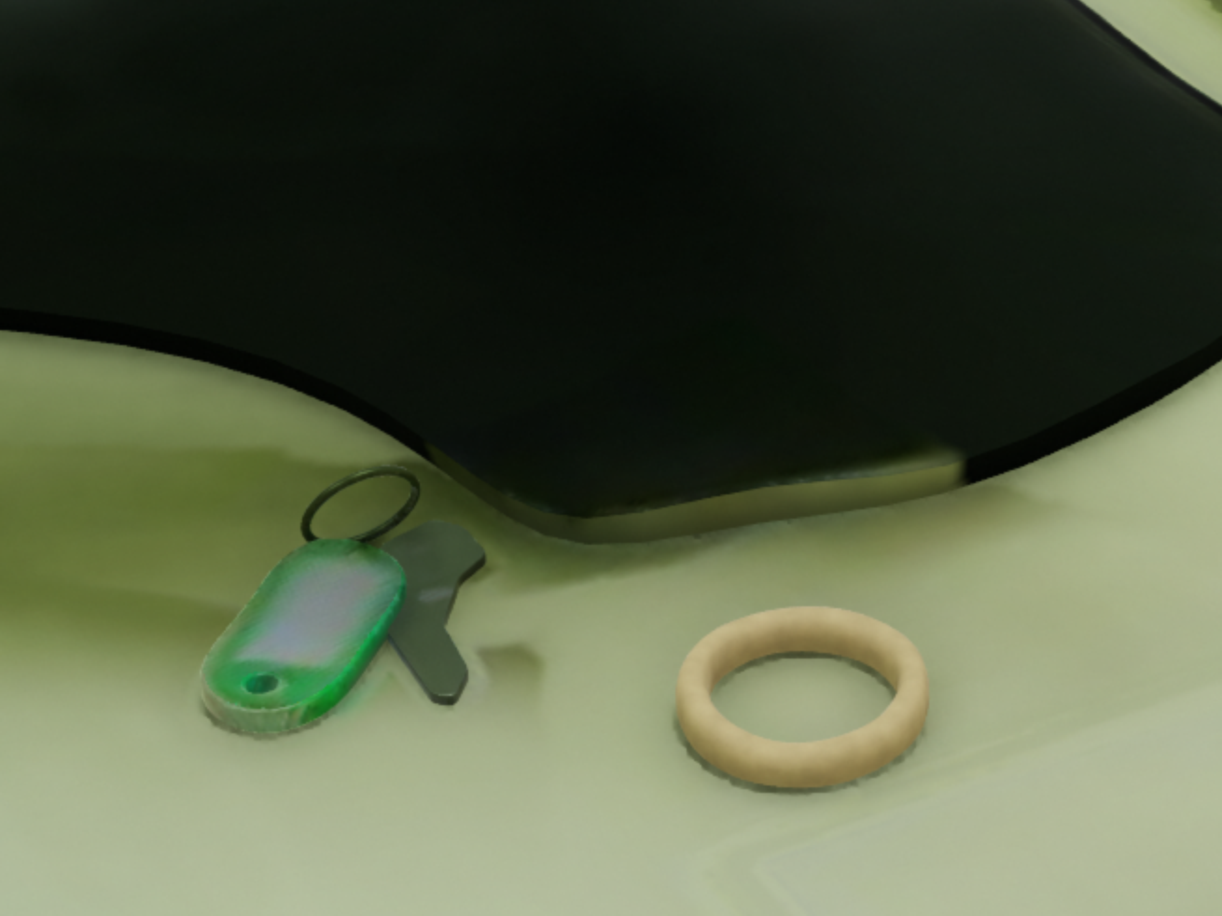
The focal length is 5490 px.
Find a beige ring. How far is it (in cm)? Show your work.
Position in the image: (696, 702)
Edges: (675, 696), (928, 696)
Span in pixels = 928 − 675 = 253 px
Actual span ≈ 3.7 cm
Distance = focal length × actual span / span in pixels = 5490 × 3.7 / 253 = 80.3 cm
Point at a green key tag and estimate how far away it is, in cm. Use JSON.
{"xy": [318, 609], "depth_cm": 84.2}
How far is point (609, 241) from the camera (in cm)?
90.2
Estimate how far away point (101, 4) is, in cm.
98.2
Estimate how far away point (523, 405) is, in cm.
88.0
